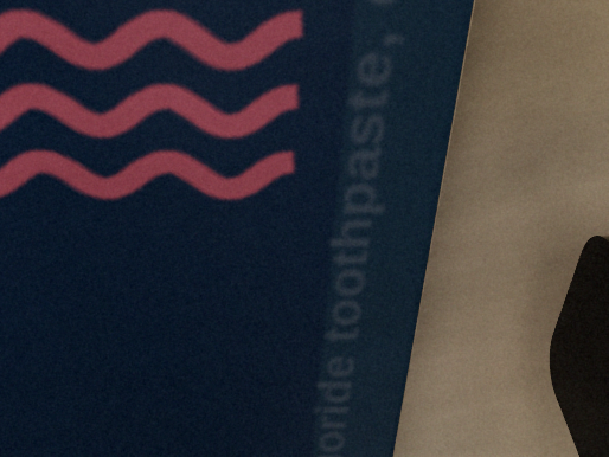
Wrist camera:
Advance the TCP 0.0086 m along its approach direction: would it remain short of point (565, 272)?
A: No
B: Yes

B

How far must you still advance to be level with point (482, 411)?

0.02 m.

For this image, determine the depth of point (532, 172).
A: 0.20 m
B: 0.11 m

B

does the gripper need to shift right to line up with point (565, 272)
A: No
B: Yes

B

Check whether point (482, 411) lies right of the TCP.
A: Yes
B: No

A

